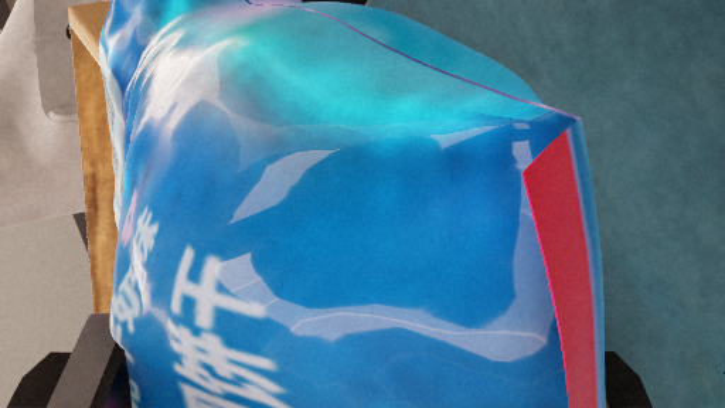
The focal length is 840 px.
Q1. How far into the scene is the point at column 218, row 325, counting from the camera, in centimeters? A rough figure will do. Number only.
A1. 9

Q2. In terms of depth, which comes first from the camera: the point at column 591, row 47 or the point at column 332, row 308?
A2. point at column 332, row 308

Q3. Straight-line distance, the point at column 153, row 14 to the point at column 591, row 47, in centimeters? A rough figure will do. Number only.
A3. 19

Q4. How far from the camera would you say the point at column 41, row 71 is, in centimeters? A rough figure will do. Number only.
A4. 62

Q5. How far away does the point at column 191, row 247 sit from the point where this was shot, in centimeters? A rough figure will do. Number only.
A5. 9

